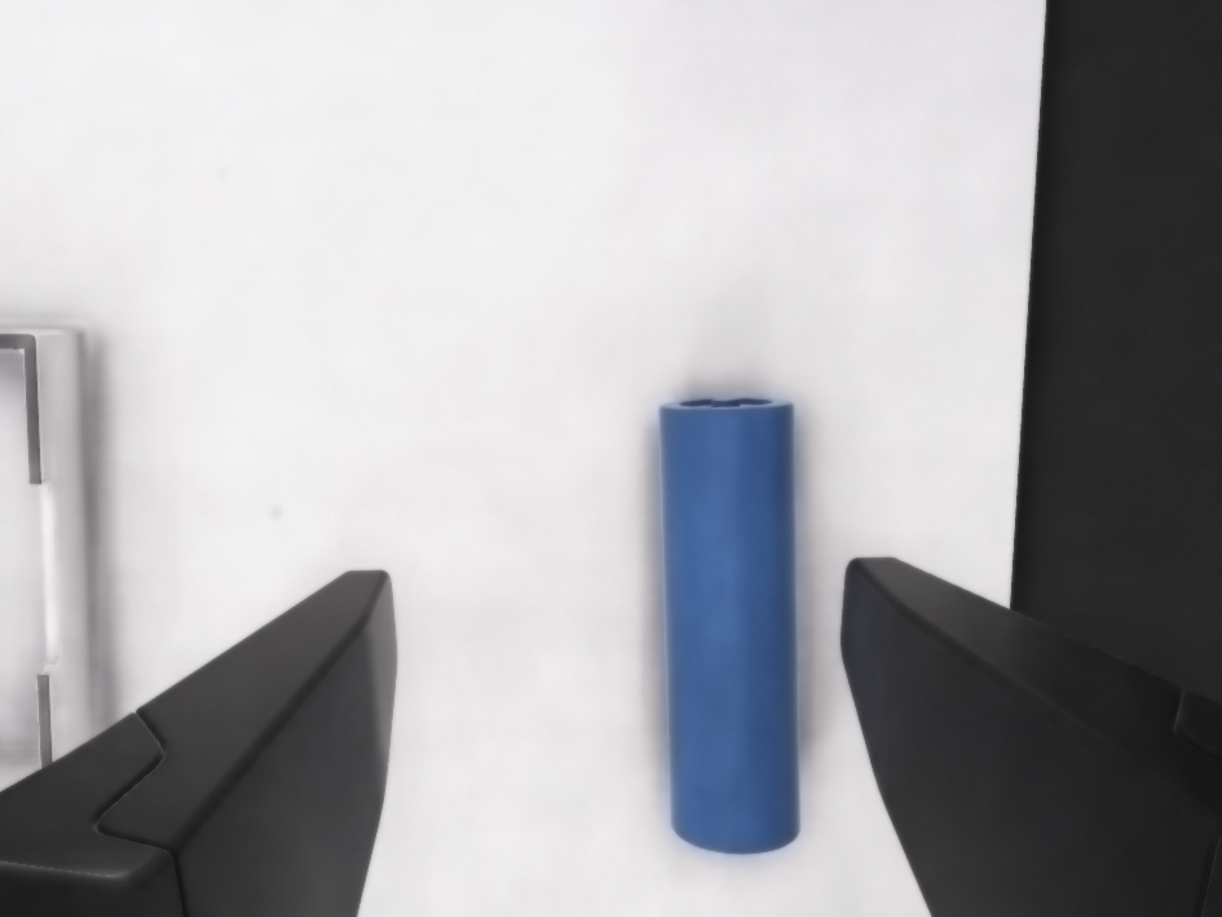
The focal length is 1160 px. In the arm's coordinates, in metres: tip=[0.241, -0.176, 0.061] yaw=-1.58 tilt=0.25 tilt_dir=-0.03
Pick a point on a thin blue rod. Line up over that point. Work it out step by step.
Thin blue rod: at (724, 510)
Where the gripper would land: (600, 556)
Offset right in the image ~ 0.012 m
Offset up in the image ~ 0.008 m
Image right, in the arm's axes = (cos(yaw), sin(yaw)) = (cos(-1.58), sin(-1.58)) = (-0.009, -1.000)
Image up, in the arm's axes = (-sin(yaw), cos(yaw)) = (1.000, -0.009)
Move = offset right * image right + offset up * image up = 0.012 * (-0.009, -1.000) + 0.008 * (1.000, -0.009) = (0.008, -0.012) m
Target = tip + move = (0.241, -0.176) + (0.008, -0.012) = (0.249, -0.188) m
Length of the move = sqrt(0.008**2 + (-0.012)**2) = 0.014 m
Lined up before moving (within 0.02 m)? 0.014 < 0.02, so yes
